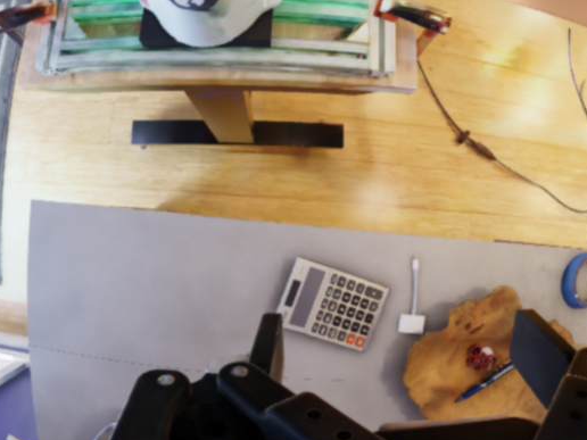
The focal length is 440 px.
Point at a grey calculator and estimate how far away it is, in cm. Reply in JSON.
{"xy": [339, 310], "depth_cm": 59.7}
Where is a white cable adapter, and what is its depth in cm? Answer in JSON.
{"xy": [412, 325], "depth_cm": 62.4}
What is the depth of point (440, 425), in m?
0.09
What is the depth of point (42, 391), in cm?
53.9
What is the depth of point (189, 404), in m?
0.10
